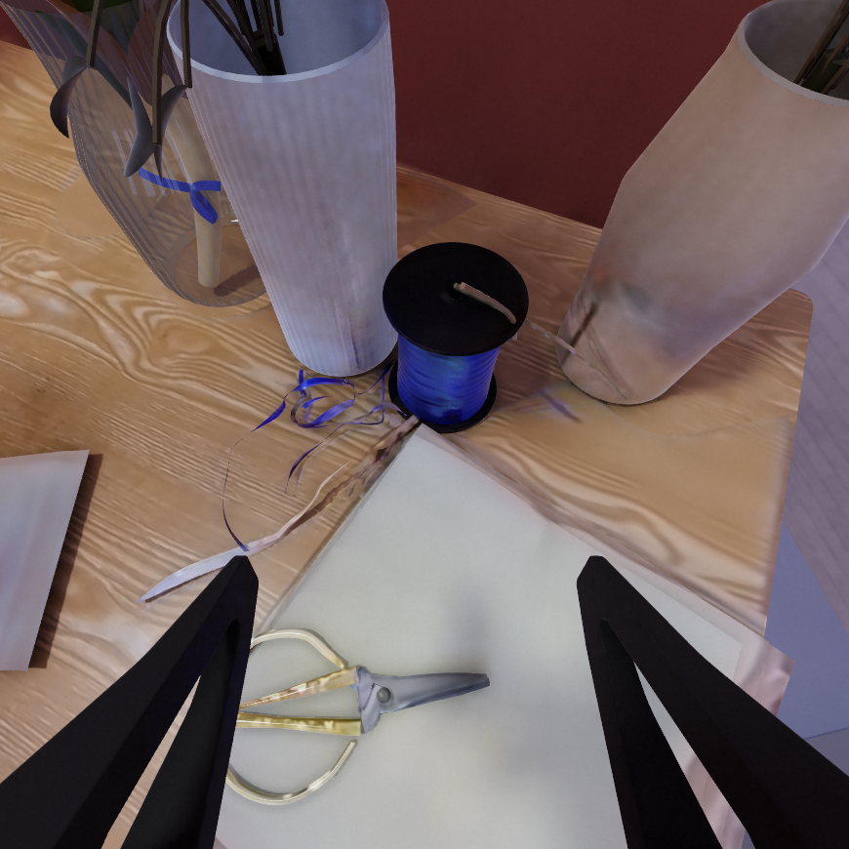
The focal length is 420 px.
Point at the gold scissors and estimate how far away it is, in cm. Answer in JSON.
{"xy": [390, 693], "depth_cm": 25.5}
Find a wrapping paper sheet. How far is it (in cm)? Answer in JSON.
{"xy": [749, 674], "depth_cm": 26.3}
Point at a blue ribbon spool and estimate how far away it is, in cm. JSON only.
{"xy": [456, 368], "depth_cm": 26.4}
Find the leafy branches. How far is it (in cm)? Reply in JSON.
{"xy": [162, 111], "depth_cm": 13.1}
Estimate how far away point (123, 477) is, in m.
0.317
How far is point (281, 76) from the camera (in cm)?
16.2
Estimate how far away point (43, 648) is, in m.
0.274
